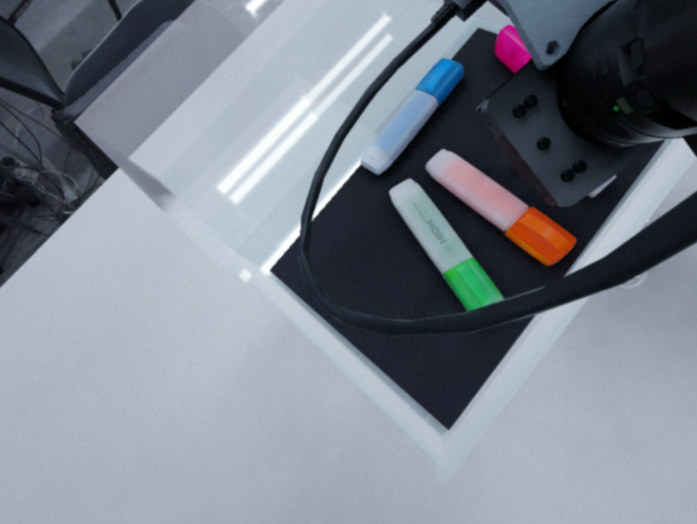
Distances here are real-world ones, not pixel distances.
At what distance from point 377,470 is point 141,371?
0.703ft

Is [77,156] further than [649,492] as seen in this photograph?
Yes

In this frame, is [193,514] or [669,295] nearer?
[669,295]

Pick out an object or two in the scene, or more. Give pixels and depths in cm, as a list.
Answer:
- blue cap (434, 81): 28.1 cm
- orange highlighter (458, 168): 25.7 cm
- blue highlighter (418, 116): 27.9 cm
- green highlighter (444, 246): 24.0 cm
- green cap (461, 277): 22.9 cm
- orange cap (552, 235): 22.0 cm

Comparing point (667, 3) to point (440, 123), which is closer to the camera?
point (667, 3)

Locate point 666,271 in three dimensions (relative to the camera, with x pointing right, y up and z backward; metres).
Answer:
(0.210, -0.006, -0.224)

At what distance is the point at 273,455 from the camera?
245mm

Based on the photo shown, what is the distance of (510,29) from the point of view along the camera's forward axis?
0.888 feet

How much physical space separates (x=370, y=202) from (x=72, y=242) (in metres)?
0.323

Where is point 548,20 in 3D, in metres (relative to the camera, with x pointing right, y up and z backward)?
(0.083, 0.100, -0.141)

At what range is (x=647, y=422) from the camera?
202 mm

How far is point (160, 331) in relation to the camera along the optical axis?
0.300 metres

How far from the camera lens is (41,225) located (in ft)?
4.908

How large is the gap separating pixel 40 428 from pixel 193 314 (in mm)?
169

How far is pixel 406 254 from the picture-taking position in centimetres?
25.9

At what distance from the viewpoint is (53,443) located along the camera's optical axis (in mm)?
290

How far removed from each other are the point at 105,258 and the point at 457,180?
1.127 feet

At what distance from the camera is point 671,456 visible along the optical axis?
0.195m
